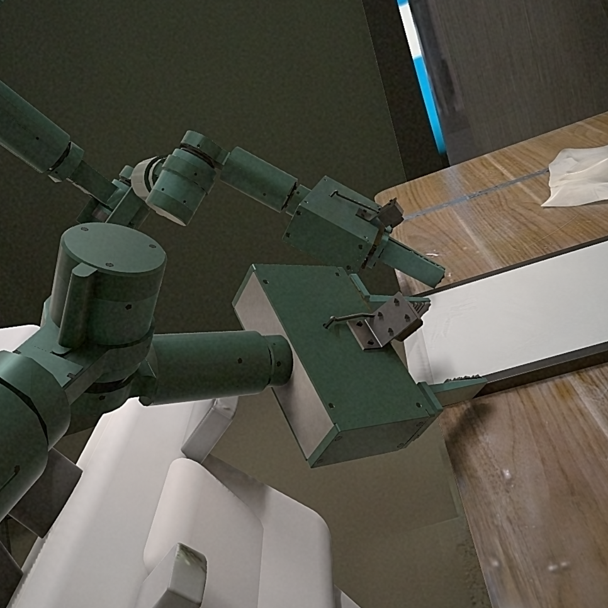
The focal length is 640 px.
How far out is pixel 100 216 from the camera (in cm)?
93.5

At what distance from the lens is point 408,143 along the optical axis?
2321 mm

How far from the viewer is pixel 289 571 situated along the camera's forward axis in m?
0.678

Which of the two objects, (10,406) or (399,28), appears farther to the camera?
(399,28)

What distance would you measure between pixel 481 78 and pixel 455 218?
152.1 centimetres

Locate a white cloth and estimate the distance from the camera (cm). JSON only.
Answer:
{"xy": [571, 174], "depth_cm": 92.6}

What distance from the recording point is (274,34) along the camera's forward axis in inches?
86.61

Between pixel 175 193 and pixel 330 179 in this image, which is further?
pixel 330 179

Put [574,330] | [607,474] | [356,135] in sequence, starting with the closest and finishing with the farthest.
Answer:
[607,474]
[574,330]
[356,135]

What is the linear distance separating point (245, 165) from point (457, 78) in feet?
5.836

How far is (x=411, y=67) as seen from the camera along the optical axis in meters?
2.218

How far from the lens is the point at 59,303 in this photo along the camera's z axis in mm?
327

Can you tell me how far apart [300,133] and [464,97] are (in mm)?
597

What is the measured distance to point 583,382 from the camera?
1.670 feet

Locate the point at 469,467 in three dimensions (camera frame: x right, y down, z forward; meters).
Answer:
(0.122, 0.120, 0.470)

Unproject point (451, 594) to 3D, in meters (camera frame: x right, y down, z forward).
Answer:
(0.326, 0.642, 1.415)

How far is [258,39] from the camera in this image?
220.4 cm

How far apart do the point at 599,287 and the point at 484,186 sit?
465 millimetres
